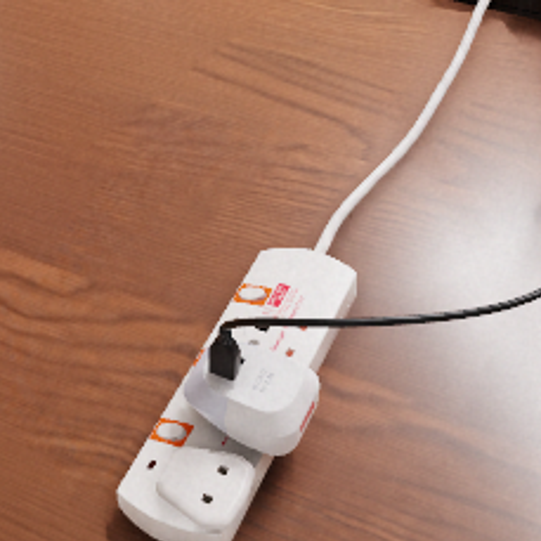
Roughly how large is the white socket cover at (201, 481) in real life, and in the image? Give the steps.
True size ≈ 4.6 cm
Endpoints: (168, 465), (244, 503)
Size in pixels = √((244 − 168)² + (503 − 465)²) = 85 px
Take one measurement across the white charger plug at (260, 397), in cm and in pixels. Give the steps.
True size ≈ 6.8 cm
Endpoints: (196, 365), (309, 422)
Size in pixels = √((309 − 196)² + (422 − 365)²) = 127 px
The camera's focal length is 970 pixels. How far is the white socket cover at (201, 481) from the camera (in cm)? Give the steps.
Distance from the camera = focal length × true size ÷ size in pixels = 970 × 4.6 ÷ 85 = 52.5 cm
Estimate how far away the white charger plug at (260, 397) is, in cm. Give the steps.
Distance from the camera = focal length × true size ÷ size in pixels = 970 × 6.8 ÷ 127 = 51.9 cm
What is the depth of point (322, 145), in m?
0.708
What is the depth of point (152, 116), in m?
0.742
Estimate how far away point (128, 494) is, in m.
0.520
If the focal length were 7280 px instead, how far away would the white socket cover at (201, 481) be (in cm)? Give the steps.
Distance from the camera = focal length × true size ÷ size in pixels = 7280 × 4.6 ÷ 85 = 394.0 cm
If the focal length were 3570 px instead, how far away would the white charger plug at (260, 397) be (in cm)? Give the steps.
Distance from the camera = focal length × true size ÷ size in pixels = 3570 × 6.8 ÷ 127 = 191.1 cm
